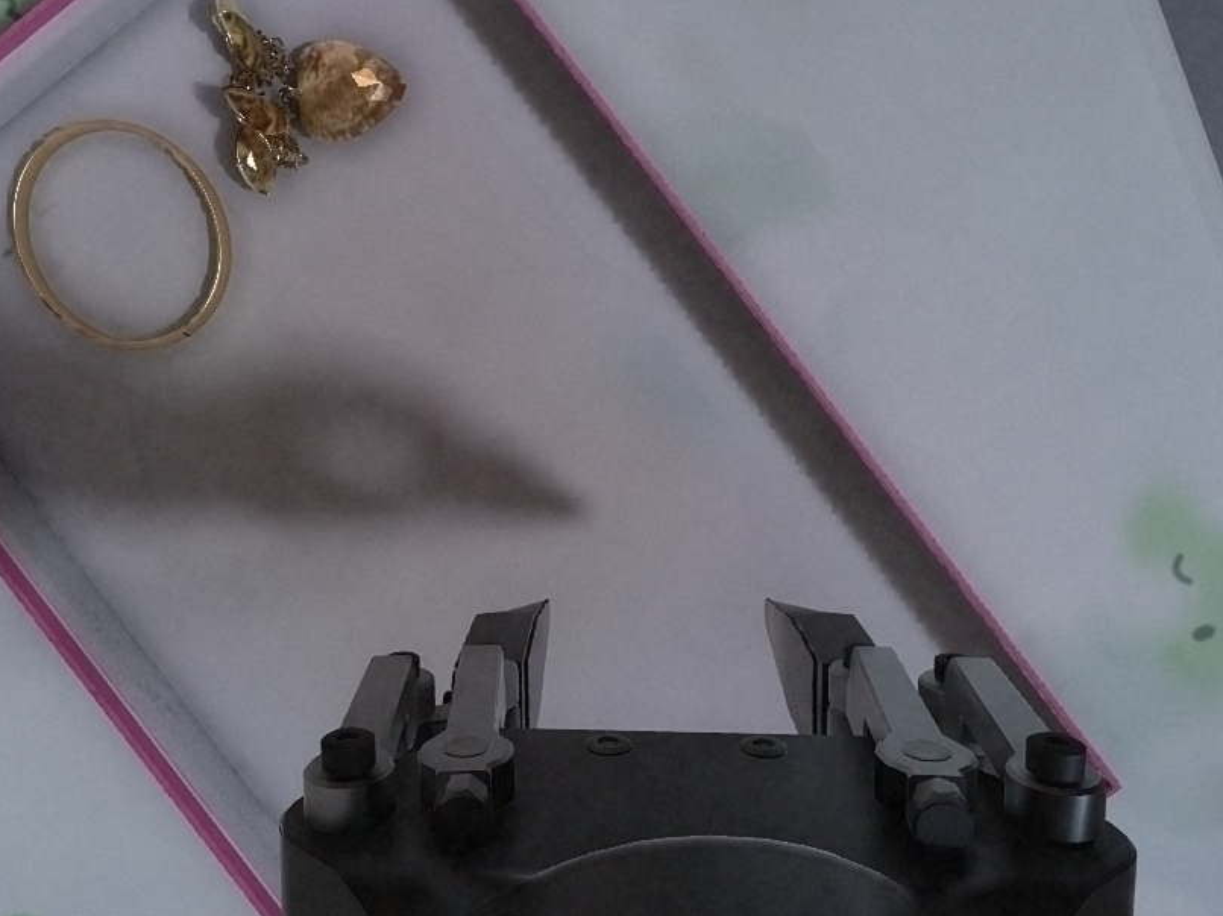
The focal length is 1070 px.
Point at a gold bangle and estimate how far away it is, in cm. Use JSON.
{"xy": [59, 310], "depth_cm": 29.0}
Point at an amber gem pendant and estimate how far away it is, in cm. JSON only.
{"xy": [342, 100], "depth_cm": 27.8}
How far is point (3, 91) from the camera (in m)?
0.282
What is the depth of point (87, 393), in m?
0.296
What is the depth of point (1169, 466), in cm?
28.6
